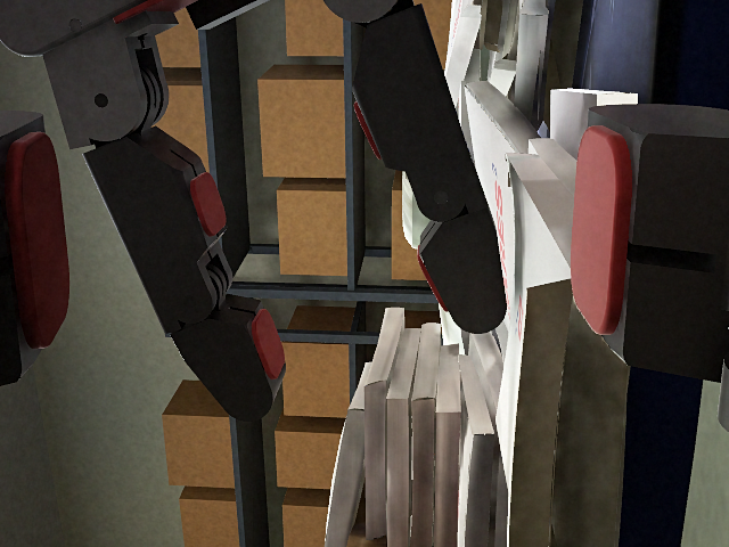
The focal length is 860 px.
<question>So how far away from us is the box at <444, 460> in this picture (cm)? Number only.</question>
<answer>61.5</answer>
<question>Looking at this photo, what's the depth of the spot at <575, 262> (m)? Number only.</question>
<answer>0.163</answer>
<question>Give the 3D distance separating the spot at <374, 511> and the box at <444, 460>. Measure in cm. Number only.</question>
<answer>11.6</answer>
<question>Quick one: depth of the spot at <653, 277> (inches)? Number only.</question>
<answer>5.3</answer>
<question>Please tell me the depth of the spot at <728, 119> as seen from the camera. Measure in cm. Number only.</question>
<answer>14.7</answer>
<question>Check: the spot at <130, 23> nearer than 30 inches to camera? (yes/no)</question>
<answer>yes</answer>
